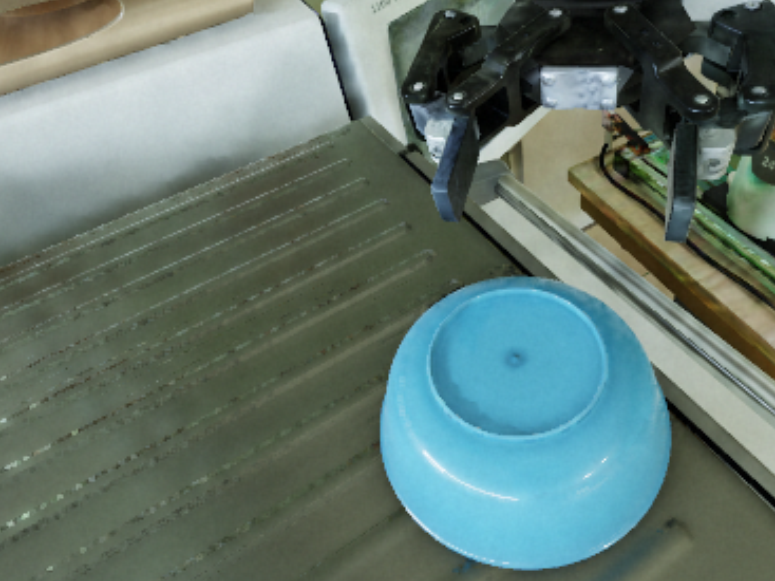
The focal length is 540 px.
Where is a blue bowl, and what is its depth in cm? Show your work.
Pixel: (558, 415)
Endpoints: (525, 276), (525, 567)
Span in the image = 567 - 276 = 291 px
Physical span ≈ 10.4 cm
Distance from the camera = focal length × physical span / span in the image = 540 × 10.4 / 291 = 19.3 cm
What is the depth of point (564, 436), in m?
0.173
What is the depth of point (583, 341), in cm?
19.7
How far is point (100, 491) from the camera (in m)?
0.220
